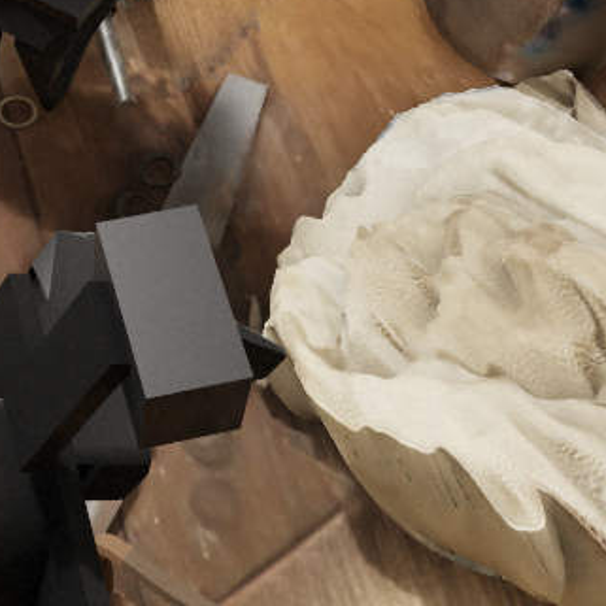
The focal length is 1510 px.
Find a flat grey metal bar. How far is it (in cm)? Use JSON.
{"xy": [225, 136], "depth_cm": 70.2}
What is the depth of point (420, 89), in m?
0.730
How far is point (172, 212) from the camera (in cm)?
32.0
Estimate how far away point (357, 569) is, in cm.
58.7
